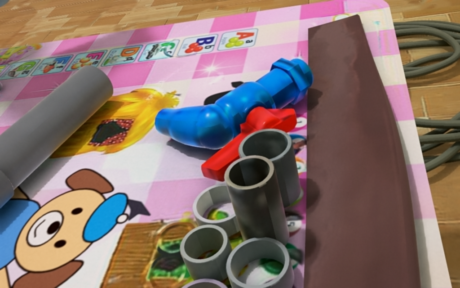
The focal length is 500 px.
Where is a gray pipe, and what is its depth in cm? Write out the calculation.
Pixel: (44, 120)
Edges: (35, 105), (66, 139)
Size in the image = sqrt((66 - 35)**2 + (139 - 105)**2) = 46 px
Real size ~ 3.2 cm
Distance = focal length * real size / size in the image = 500 * 3.2 / 46 = 34.8 cm
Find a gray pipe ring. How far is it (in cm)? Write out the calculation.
Pixel: (214, 267)
Edges: (204, 278), (207, 224)
Size in the image = sqrt((207 - 204)**2 + (278 - 224)**2) = 54 px
Real size ~ 2.7 cm
Distance = focal length * real size / size in the image = 500 * 2.7 / 54 = 25.0 cm
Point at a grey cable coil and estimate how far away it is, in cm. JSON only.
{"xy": [418, 121], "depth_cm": 73.3}
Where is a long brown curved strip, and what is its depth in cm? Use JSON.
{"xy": [352, 156], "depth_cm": 28.4}
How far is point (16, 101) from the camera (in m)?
0.447
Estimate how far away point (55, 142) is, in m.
0.349
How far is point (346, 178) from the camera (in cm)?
27.3
